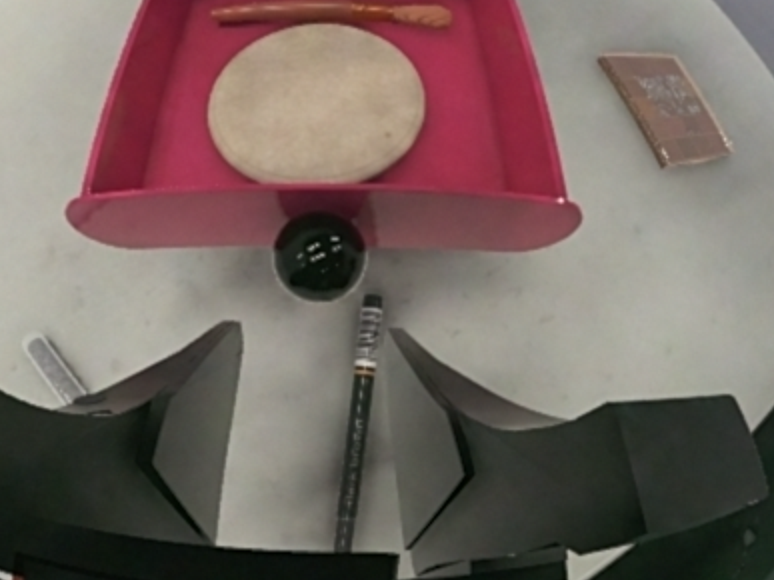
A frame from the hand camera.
For the beige round powder puff versus the orange makeup brush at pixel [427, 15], the item nearer the tool tip is the beige round powder puff.
To be in line with the long dark makeup pencil, the fingertips should slide 16 millimetres to the right.
To be in line with the brown pink eyeshadow palette, the fingertips should slide 258 millimetres to the right.
The gap from the gripper tips to the spot at pixel [623, 149] is around 276 millimetres.
